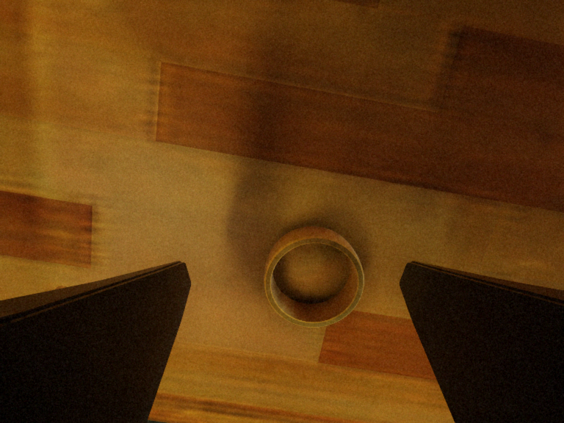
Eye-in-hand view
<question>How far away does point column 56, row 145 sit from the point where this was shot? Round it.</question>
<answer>It's 12 cm away.</answer>
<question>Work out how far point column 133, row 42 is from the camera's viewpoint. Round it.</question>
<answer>Maybe 11 cm.</answer>
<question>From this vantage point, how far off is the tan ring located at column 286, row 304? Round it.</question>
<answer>Maybe 13 cm.</answer>
